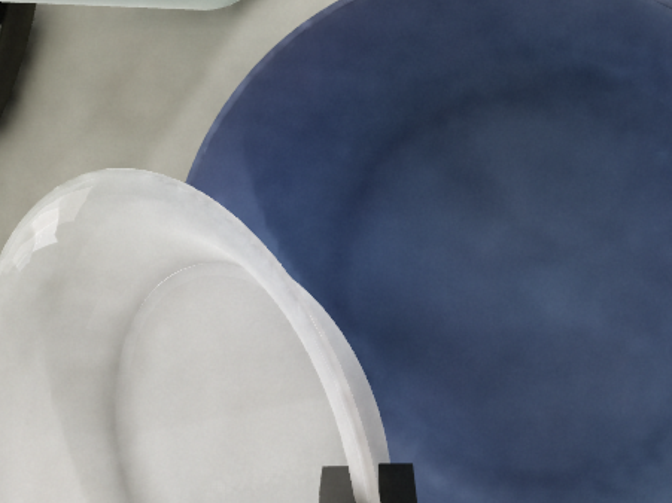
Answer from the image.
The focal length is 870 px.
depth order the spot at pixel (376, 159) vs the spot at pixel (411, 26) - farther: The spot at pixel (376, 159)
the spot at pixel (429, 384) range from camera: 10.9 inches
shallower of the spot at pixel (195, 424) and the spot at pixel (409, 140): The spot at pixel (195, 424)
depth to the spot at pixel (544, 52): 9.6 inches
